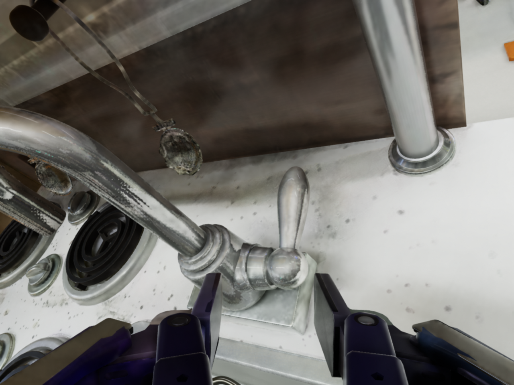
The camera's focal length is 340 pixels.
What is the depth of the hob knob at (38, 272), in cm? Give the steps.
Actual size ≈ 3.4 cm
Opposite edges: (28, 279), (52, 264)
Apparent size = √((52 - 28)² + (279 - 264)²) = 28 px
Depth = focal length × actual size / apparent size = 340 × 3.4 / 28 = 41.3 cm
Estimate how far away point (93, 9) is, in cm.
21.0
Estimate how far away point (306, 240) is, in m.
0.255
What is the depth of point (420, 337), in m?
0.089
